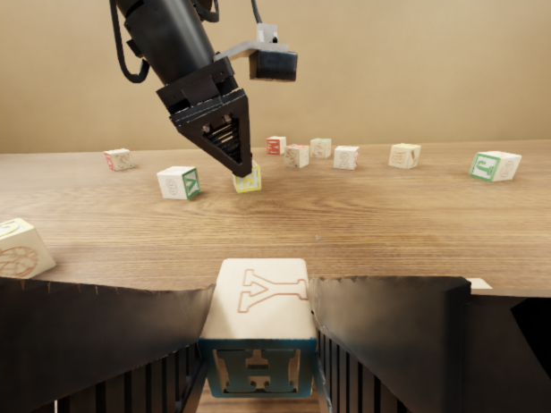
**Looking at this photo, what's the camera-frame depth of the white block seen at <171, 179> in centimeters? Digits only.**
24

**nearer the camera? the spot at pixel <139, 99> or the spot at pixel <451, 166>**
spot at pixel <451, 166>

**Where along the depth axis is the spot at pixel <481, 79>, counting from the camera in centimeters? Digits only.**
44

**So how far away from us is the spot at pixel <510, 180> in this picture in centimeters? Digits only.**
27

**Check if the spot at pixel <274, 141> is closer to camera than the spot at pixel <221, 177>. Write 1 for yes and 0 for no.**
0

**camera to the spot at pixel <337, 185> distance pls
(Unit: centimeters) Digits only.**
27

